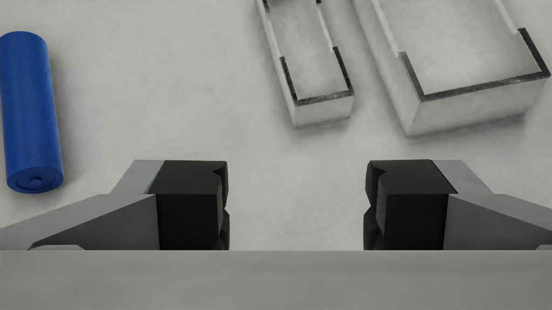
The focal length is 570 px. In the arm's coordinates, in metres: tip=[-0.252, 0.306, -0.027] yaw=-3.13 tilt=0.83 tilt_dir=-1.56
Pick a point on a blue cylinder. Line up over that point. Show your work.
Blue cylinder: pixel (32, 154)
Going straight down, the gripper lands at: (289, 293)
Gap right in the image ≈ -0.069 m
Gap up in the image ≈ 0.034 m
Image right, in the arm's axes = (cos(yaw), sin(yaw)) = (cos(-3.13), sin(-3.13)) = (-1.000, -0.012)
Image up, in the arm's axes = (-sin(yaw), cos(yaw)) = (0.012, -1.000)
Move = gap right * image right + gap up * image up = -0.069 * (-1.000, -0.012) + 0.034 * (0.012, -1.000) = (0.069, -0.033) m
Goal = tip + move = (-0.252, 0.306) + (0.069, -0.033) = (-0.183, 0.273) m
Length of the move = sqrt(0.069^2 + (-0.033)^2) = 0.076 m
Lined up to begin with (within 0.02 m)? 0.076 >= 0.02, so no
